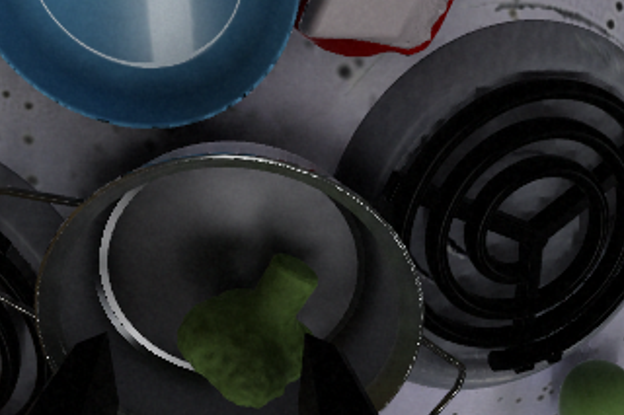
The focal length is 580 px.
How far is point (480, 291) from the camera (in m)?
0.187
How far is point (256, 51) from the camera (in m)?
0.133
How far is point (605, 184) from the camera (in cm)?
15.7
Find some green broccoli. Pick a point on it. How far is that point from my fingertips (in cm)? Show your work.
Where the fingertips would meet: pixel (206, 369), depth ≈ 14.9 cm
Green broccoli: pixel (229, 328), depth ≈ 14.9 cm
Forward = object depth − fingertip depth = 14.9 − 14.9 = 0.0 cm
Right of the fingertips ≈ 0.6 cm
Down from the fingertips ≈ -1.1 cm
Total distance = √(forward² + right² + down²) = √(0.0² + 0.6² + (-1.1)²) = 1.3 cm
